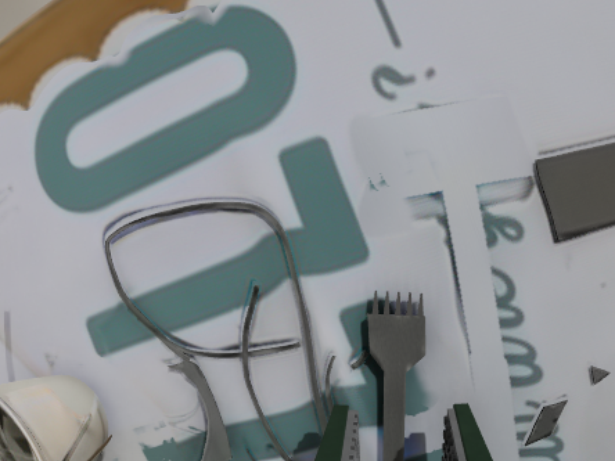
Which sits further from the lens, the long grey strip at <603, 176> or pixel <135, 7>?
It would be pixel <135, 7>.
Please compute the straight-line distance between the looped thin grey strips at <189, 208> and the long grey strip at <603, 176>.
My estimate is 14.3cm.
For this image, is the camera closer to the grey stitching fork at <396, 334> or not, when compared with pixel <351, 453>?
no
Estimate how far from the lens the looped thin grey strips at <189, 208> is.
Roughly 16.8cm.
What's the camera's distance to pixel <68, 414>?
Somewhere near 15.4cm.
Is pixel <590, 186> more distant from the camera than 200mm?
no
